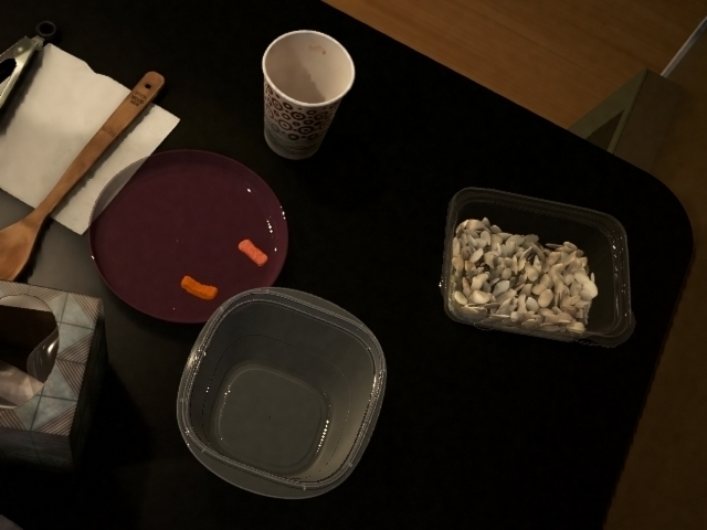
Depth reading at the clear plastic container near (521, 210)? 35.5 inches
Depth reading at the surface at (378, 305)? 35.0 inches
Depth reading at the purple plate near (162, 222)? 34.5 inches
Depth reading at the wooden spoon near (27, 230)? 33.0 inches
Depth reading at the surface at (333, 162)? 37.5 inches
Depth reading at the surface at (705, 20)? 64.7 inches
whether the surface at (569, 51) is farther from the viewer than the surface at (87, 91)
Return a boolean. true
